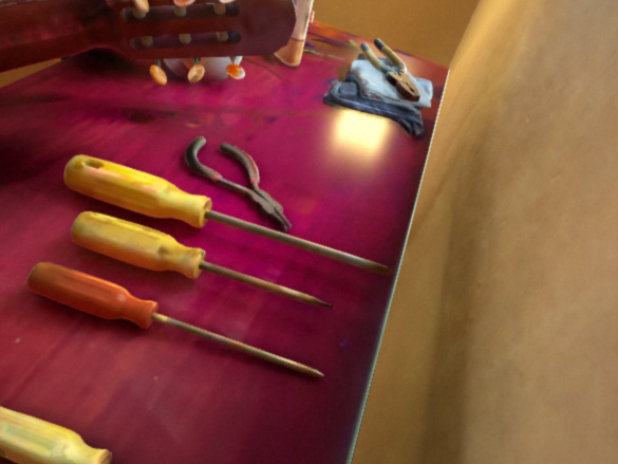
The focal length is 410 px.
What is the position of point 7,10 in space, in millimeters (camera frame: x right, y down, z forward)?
(-237, -175, 317)

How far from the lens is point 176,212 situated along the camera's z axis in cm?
31.4

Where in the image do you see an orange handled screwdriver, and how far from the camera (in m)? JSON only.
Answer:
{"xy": [89, 299], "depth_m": 0.247}

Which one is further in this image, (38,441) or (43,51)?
(43,51)

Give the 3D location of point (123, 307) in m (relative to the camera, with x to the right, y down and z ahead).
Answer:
(-0.115, 0.046, 0.251)

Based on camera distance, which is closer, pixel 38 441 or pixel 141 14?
pixel 38 441

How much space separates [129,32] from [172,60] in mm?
106

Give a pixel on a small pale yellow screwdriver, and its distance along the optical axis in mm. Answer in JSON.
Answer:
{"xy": [20, 434], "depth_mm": 193}

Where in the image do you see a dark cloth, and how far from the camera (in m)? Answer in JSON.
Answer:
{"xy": [349, 90], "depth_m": 0.514}

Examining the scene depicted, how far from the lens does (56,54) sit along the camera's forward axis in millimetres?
353

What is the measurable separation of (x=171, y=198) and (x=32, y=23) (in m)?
0.185

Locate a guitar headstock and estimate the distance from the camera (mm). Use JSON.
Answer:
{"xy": [267, 29], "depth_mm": 386}

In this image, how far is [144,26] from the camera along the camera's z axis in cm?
35.7

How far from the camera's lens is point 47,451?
19.0 cm

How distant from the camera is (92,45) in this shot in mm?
364

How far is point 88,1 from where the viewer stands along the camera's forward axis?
1.101 ft

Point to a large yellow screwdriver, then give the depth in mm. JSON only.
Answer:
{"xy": [133, 189], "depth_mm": 308}

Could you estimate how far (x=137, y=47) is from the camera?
1.237ft

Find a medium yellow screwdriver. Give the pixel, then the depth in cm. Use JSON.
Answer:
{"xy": [135, 251], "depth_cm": 27.6}

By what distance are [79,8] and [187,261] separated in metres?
0.239

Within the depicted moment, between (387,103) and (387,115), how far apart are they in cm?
1.7

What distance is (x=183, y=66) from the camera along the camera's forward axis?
0.463 m

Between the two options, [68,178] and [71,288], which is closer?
[71,288]
